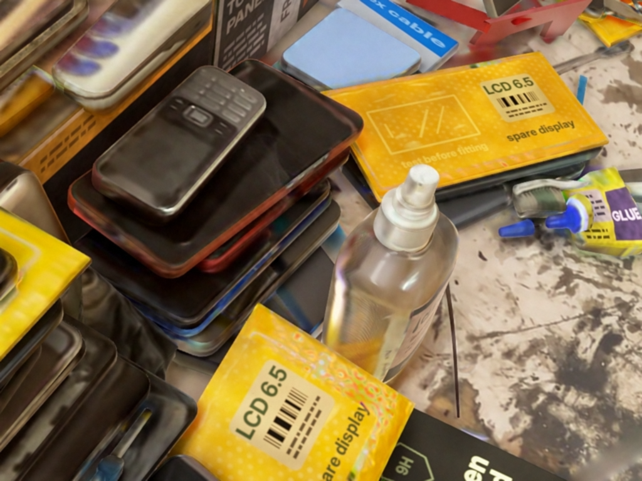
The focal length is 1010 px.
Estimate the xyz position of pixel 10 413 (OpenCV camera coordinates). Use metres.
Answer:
(-0.121, 0.068, 0.393)

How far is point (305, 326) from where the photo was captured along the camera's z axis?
20.61 inches

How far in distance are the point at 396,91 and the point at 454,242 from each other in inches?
6.75

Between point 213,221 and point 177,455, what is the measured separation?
118 millimetres

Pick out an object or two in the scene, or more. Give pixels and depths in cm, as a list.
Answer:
- yellow glue tube (596, 212): 60.0 cm
- red phone stand (486, 32): 66.0 cm
- white phone (103, 89): 46.8 cm
- keypad phone (159, 175): 48.9 cm

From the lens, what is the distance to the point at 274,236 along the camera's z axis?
1.708 ft

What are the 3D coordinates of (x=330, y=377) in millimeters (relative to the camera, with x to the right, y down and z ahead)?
(5, 64, 470)

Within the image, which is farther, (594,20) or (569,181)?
(594,20)

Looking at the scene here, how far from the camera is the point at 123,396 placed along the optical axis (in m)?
0.43

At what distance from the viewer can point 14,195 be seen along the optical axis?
432 mm

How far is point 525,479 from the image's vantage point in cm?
50.0

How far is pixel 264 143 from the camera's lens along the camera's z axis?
53.7cm

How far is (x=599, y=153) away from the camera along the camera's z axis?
637 millimetres

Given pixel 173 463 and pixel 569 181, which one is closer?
pixel 173 463

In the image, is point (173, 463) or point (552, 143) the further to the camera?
point (552, 143)

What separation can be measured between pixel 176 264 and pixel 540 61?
0.31 meters

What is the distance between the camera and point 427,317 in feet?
1.62

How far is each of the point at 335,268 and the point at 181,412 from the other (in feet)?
0.32
